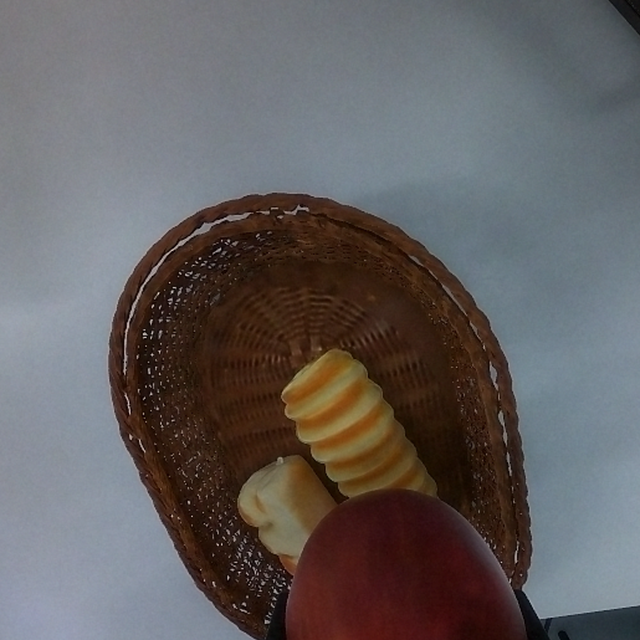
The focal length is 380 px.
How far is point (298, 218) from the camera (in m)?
0.188
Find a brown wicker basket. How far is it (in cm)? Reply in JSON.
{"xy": [234, 357], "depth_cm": 28.9}
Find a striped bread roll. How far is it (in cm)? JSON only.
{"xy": [359, 446], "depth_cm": 24.8}
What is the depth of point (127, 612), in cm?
42.2
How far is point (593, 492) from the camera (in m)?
0.298
